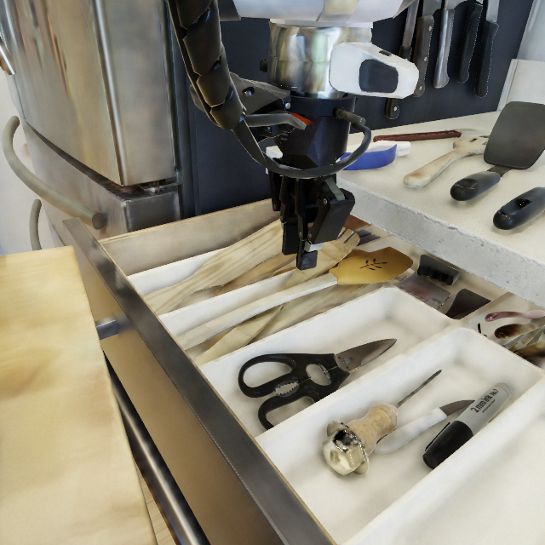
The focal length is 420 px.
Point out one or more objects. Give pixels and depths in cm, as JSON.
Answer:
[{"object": "yellow utensil", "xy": [368, 267], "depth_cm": 52.4}, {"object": "chef knife", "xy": [487, 34], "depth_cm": 78.1}, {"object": "black spatula", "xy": [521, 129], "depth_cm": 58.6}, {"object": "kitchen knife", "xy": [442, 74], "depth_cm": 75.3}, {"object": "wooden slotted turner", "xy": [465, 141], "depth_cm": 65.1}, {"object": "black handled peeler", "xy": [524, 206], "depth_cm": 41.0}]

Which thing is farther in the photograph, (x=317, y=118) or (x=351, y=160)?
(x=317, y=118)

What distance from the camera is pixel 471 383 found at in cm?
44.3

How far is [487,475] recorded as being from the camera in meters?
0.355

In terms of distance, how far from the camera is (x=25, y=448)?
0.207 metres

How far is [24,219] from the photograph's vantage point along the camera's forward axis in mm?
1804

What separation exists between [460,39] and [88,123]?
660mm

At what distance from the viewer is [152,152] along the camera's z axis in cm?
55.5

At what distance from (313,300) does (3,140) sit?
83.8 centimetres

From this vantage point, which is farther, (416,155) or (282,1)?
(416,155)

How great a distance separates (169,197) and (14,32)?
0.400 metres

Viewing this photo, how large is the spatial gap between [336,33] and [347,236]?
293 millimetres

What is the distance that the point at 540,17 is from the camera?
0.847 meters

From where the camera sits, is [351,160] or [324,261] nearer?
[351,160]

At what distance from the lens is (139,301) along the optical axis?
36.1 cm

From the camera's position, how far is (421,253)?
665mm

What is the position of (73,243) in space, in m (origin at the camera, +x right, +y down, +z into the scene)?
(-0.220, -0.032, 0.469)

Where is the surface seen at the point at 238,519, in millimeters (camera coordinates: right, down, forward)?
(-20, 146, 251)
